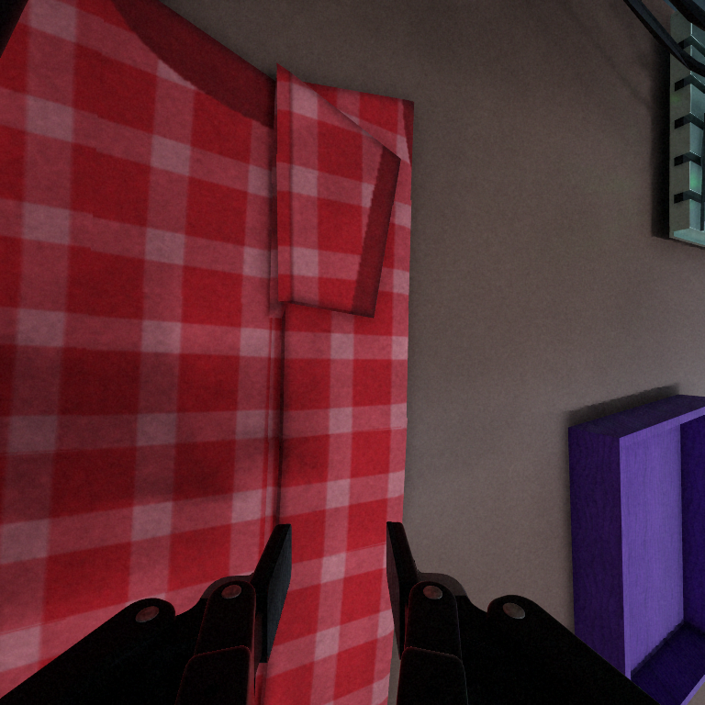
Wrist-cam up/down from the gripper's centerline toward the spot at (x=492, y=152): up
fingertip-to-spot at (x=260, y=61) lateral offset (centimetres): left: 4.2
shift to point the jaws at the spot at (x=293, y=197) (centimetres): left: 2.4, up: 15.2
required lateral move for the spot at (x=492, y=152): right
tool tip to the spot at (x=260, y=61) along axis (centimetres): 3.7
